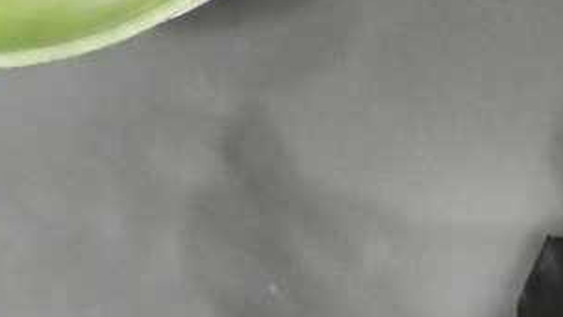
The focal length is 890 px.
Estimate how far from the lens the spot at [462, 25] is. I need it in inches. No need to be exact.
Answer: 10
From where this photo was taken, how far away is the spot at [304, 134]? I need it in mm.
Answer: 257
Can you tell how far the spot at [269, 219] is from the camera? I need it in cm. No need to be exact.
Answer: 26
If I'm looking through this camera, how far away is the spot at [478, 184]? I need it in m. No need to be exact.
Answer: 0.26
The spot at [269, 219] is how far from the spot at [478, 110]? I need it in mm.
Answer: 68
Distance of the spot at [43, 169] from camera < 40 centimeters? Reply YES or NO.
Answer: YES.
